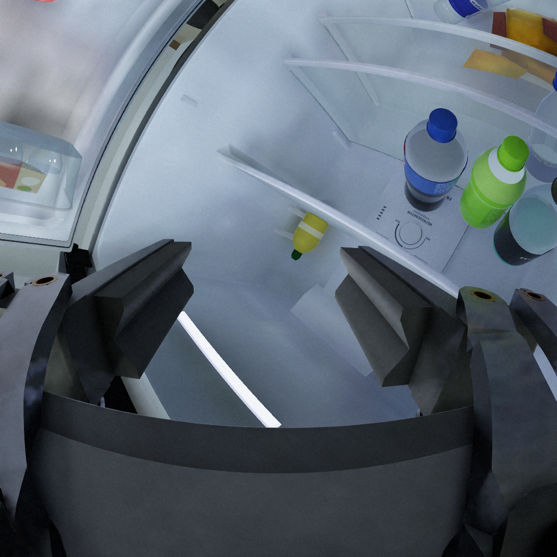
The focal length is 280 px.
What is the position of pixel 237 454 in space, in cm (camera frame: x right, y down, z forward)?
(-0.3, 1.5, 2.0)

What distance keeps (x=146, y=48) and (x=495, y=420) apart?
34.5 centimetres

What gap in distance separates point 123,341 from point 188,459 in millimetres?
47

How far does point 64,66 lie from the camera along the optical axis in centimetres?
18.6

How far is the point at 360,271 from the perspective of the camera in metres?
0.080

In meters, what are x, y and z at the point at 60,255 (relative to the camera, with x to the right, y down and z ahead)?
(-0.336, -0.035, 0.336)

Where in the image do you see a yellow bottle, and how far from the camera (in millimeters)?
(309, 240), 553 millimeters

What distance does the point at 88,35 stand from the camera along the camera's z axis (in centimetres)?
18.0

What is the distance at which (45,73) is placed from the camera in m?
0.173

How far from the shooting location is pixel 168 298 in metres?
0.086

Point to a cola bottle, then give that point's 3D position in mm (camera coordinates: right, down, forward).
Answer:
(421,159), at (166, -137, 272)

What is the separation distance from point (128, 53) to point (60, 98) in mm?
99

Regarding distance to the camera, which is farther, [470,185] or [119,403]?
[470,185]

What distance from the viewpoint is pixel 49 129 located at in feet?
0.723

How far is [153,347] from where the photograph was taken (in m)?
0.067

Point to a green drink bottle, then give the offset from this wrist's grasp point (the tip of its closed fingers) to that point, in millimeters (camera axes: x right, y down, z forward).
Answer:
(477,205), offset (265, -90, 177)

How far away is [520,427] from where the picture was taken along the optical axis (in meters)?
0.015

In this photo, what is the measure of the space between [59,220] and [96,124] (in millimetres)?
131

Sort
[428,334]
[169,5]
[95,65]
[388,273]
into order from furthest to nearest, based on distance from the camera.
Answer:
[95,65] → [169,5] → [388,273] → [428,334]

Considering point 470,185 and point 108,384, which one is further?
point 470,185
